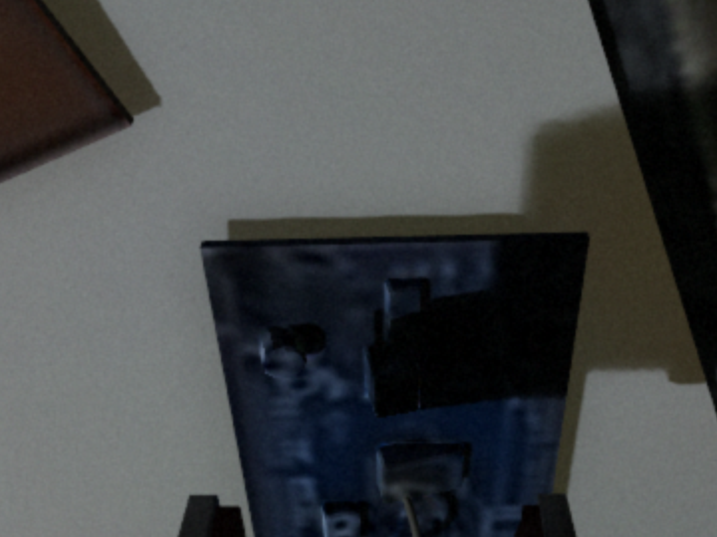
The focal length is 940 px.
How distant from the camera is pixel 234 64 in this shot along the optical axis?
0.394 ft

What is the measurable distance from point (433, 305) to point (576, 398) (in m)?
0.04

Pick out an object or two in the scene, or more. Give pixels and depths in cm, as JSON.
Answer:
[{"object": "blue circuit board", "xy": [435, 345], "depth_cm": 14.2}]

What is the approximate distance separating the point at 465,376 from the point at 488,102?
0.05 meters

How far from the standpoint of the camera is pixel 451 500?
16.6 cm

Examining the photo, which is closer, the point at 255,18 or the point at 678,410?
the point at 255,18

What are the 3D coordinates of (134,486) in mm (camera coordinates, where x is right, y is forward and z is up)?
(-41, 174, -41)

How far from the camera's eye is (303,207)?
0.438 ft

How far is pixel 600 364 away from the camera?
15.1 cm

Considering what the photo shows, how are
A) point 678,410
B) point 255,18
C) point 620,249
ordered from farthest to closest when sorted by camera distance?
1. point 678,410
2. point 620,249
3. point 255,18

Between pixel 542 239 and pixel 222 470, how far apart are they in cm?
7.7

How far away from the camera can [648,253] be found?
0.14 metres

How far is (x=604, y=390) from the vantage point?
15.5 centimetres

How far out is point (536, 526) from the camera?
11.3 centimetres

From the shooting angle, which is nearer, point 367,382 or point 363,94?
point 363,94

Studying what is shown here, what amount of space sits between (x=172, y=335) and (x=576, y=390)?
6.7 centimetres

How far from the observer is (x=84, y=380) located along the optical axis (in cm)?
15.7

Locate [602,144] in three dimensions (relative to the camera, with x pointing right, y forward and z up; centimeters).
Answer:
(3.3, 12.5, 1.7)
